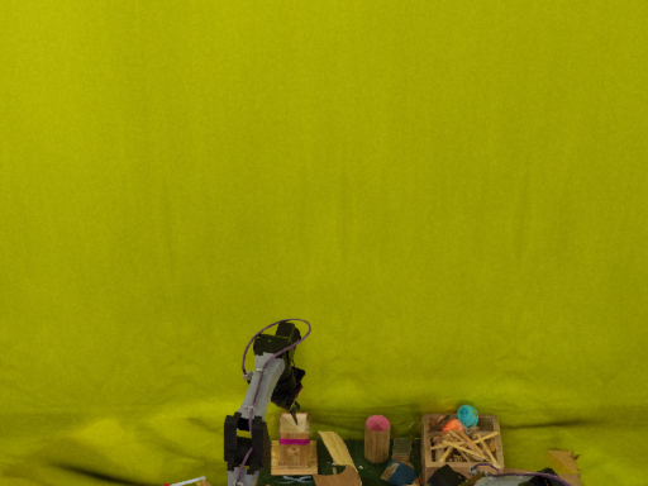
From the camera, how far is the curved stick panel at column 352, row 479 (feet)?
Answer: 10.2
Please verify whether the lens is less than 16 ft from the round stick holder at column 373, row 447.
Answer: Yes.
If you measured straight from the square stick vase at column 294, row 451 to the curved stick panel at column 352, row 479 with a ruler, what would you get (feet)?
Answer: 0.5
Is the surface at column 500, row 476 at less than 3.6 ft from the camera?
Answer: No.
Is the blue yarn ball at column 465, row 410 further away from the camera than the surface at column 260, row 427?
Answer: Yes.
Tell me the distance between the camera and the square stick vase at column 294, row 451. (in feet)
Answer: 10.4
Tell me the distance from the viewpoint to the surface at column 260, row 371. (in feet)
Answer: 9.3
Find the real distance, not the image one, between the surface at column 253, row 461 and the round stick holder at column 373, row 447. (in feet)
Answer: 1.6
